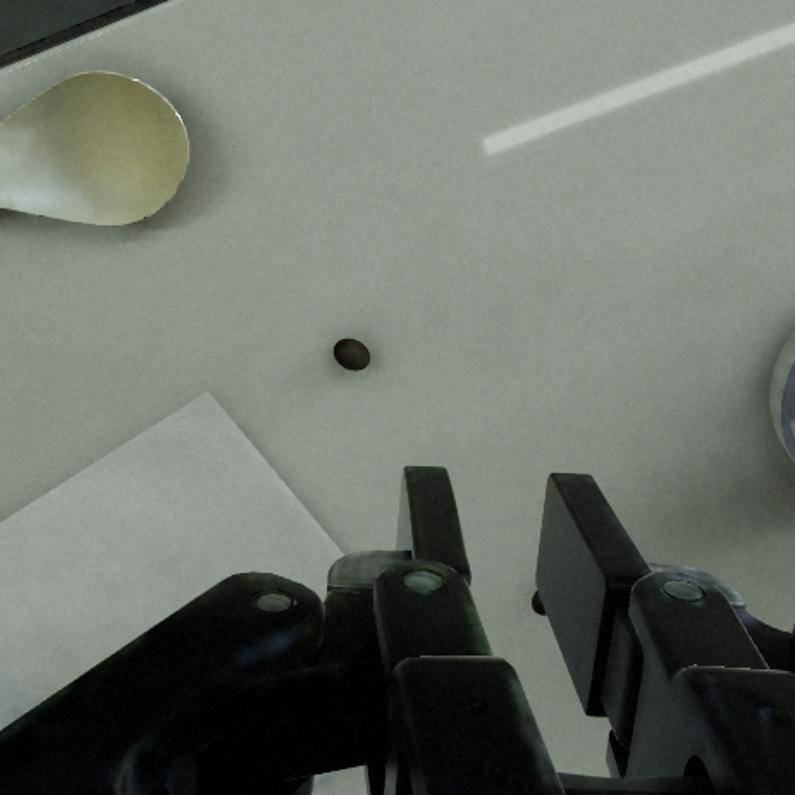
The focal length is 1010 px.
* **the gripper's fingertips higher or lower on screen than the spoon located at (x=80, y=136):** lower
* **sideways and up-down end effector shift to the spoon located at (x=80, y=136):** left 0.09 meters, up 0.06 meters
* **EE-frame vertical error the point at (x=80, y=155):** up 0.05 meters
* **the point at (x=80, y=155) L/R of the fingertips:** left
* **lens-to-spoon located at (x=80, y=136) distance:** 0.24 meters
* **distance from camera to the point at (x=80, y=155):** 0.24 meters
